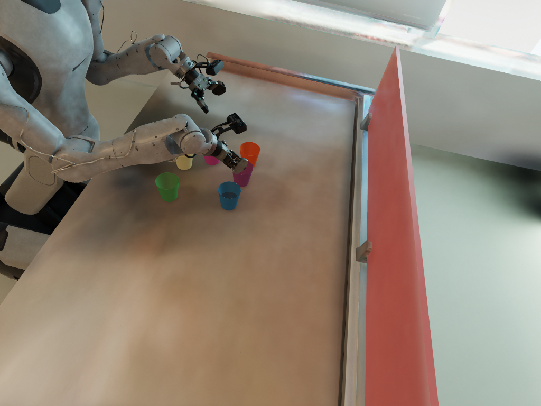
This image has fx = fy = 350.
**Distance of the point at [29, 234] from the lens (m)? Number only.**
1.521

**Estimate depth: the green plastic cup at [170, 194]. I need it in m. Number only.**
1.197

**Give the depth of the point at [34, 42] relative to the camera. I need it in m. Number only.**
0.848

